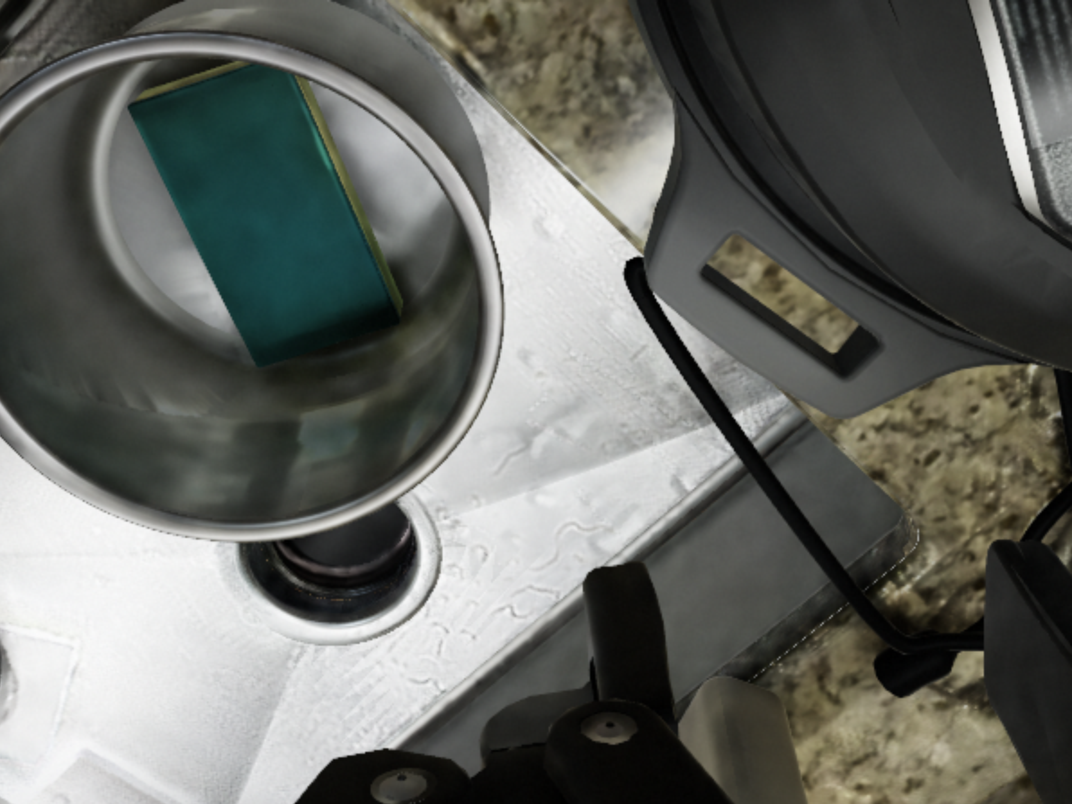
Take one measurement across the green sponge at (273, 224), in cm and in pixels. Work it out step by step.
Real size: about 12.8 cm
Edges: (207, 70), (326, 346)
Size in the image = sqrt((326 - 207)^2 + (346 - 70)^2) = 301 px
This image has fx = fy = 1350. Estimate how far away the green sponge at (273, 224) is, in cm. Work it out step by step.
Depth = focal length * real size / size in the image = 1350 * 12.8 / 301 = 57.4 cm
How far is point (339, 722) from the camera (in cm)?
75.2
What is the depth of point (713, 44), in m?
0.240
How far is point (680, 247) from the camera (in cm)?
27.1
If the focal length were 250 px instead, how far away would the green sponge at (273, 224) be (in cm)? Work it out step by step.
Depth = focal length * real size / size in the image = 250 * 12.8 / 301 = 10.6 cm
